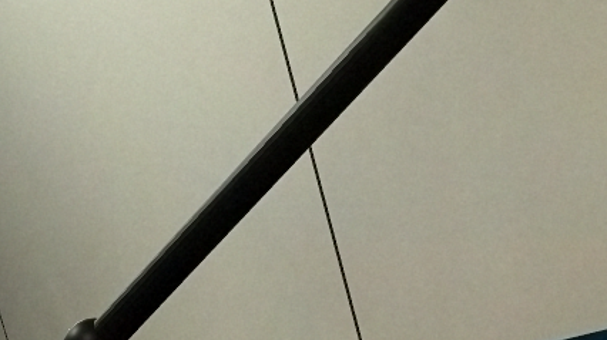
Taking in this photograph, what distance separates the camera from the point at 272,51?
1.789 m

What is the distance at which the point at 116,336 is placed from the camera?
2.995 feet

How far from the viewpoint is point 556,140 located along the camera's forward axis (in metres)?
1.374

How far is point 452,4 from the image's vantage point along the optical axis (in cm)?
145.3

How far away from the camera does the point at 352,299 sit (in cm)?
179.3

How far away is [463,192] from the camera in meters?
1.526

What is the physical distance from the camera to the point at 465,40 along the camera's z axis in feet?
4.761

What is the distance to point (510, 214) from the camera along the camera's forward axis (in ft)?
4.812

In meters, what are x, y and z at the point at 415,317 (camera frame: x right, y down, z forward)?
(0.125, 0.165, 1.679)

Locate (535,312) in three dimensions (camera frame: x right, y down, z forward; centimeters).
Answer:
(22.7, 14.0, 147.8)

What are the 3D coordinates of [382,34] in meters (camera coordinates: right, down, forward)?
(0.043, -0.073, 0.819)

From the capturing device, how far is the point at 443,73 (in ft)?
4.912

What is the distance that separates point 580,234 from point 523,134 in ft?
0.356
